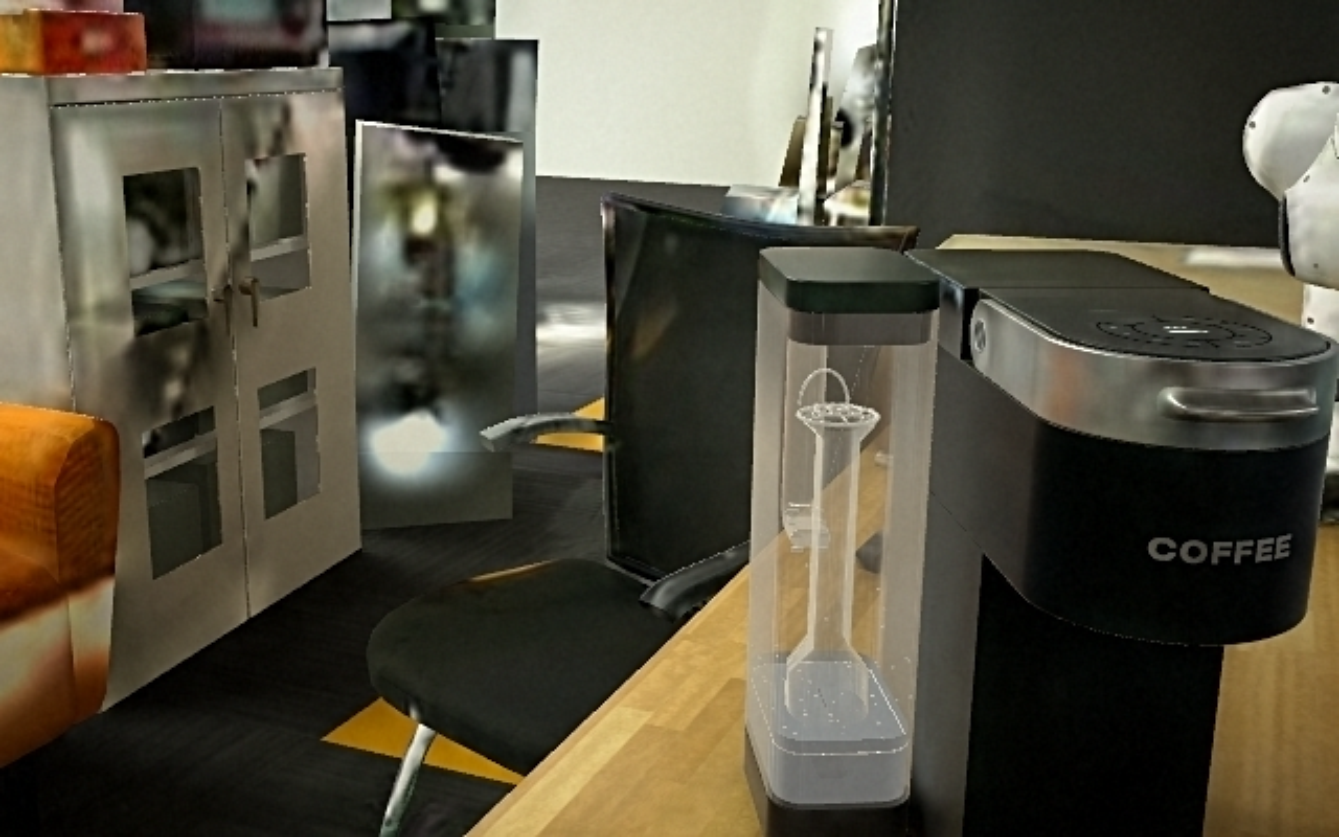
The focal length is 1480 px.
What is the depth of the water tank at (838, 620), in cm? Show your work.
Physical size ~ 26.1 cm
Edges: (832, 809), (848, 314)
Size in the image = sqrt((848 - 832)**2 + (809 - 314)**2) = 495 px
Distance = focal length * physical size / size in the image = 1480 * 26.1 / 495 = 78.0 cm
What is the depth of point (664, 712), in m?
0.957
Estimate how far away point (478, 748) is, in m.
1.534
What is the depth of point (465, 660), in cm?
167.4
